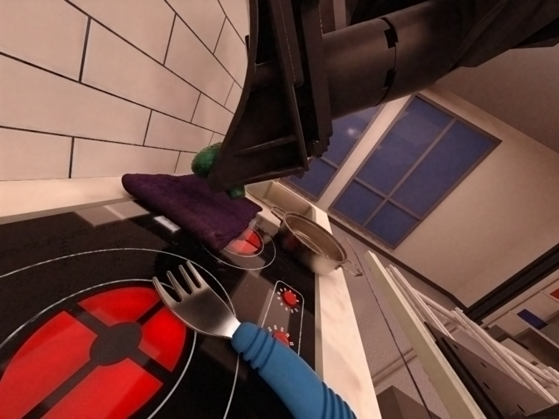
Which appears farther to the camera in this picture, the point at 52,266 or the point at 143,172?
the point at 143,172

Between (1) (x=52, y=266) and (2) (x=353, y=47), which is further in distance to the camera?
(2) (x=353, y=47)

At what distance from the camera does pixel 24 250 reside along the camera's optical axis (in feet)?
0.251

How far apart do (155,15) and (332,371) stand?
281 mm

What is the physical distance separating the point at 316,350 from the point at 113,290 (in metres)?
0.125

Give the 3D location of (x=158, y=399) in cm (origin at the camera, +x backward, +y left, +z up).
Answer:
(-6.1, 4.6, -7.2)

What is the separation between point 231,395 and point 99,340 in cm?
6.0

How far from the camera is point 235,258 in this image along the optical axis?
0.473 ft

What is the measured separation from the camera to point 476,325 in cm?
36.4

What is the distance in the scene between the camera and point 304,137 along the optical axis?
0.446 feet

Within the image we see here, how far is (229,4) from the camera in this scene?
0.527 ft

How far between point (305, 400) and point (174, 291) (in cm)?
8.6

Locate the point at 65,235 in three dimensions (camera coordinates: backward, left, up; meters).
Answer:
(-0.090, 0.119, -0.015)

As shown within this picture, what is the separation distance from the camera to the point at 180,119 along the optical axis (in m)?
0.185

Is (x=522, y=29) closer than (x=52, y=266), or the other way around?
(x=52, y=266)

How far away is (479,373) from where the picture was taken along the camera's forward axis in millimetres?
186

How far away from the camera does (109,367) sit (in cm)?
6.2

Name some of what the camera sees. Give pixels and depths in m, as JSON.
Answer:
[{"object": "round metal container", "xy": [298, 243], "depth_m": 0.180}, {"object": "purple folded cloth", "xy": [170, 192], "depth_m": 0.141}, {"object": "blue handled utensil", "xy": [200, 311], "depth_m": 0.092}]
